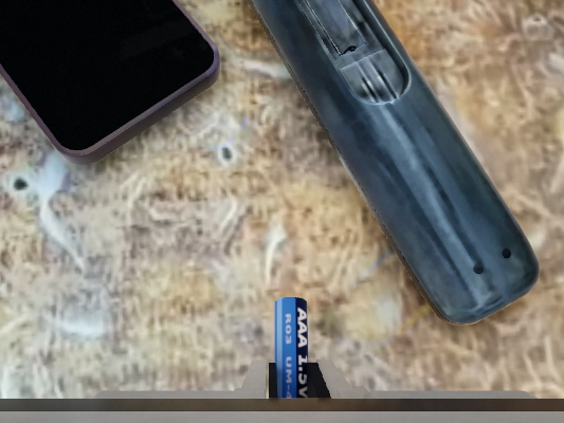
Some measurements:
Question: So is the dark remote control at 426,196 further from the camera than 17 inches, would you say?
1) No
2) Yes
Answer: 1

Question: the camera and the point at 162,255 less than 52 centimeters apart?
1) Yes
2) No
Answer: 1

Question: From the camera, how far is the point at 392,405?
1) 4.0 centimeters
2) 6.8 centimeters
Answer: 2

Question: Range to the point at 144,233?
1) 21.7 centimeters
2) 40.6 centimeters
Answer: 1

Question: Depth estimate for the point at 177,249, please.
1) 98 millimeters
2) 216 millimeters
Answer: 2

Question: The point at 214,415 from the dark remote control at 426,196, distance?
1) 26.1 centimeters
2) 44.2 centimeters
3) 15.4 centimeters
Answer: 3

